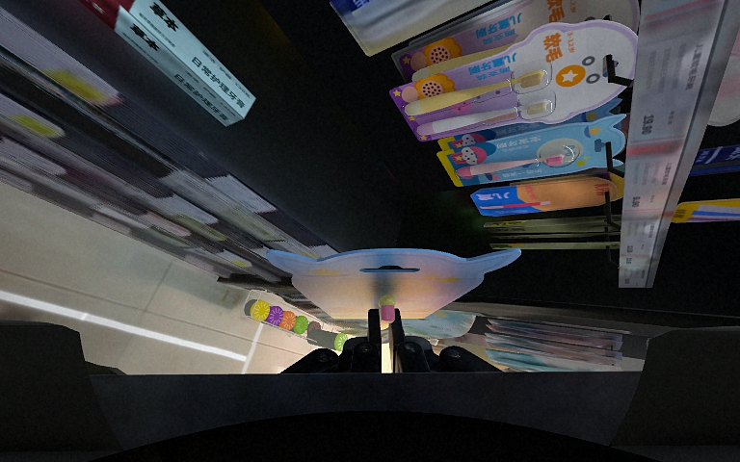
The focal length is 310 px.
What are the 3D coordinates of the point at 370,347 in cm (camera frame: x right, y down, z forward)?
(0.0, 5.3, 13.9)

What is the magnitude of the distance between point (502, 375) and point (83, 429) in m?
0.022

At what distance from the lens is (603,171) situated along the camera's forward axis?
409mm

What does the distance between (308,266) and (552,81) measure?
29.6 cm

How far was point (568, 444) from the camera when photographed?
22 mm

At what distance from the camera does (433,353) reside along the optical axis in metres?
0.145

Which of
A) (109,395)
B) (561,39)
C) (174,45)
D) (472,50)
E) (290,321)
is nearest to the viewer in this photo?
(109,395)

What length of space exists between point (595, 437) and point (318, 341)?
1.348 meters

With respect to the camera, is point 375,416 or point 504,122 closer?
point 375,416

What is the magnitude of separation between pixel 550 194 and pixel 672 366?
513 millimetres

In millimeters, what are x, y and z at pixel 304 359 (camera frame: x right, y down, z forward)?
(-28, 55, 133)

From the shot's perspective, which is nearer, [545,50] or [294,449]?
[294,449]

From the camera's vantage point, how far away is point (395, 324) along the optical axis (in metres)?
0.164

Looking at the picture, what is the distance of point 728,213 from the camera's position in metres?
0.417

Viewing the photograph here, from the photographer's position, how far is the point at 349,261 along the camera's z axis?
0.106 meters

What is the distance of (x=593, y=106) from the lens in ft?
0.967

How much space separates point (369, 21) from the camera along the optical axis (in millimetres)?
298
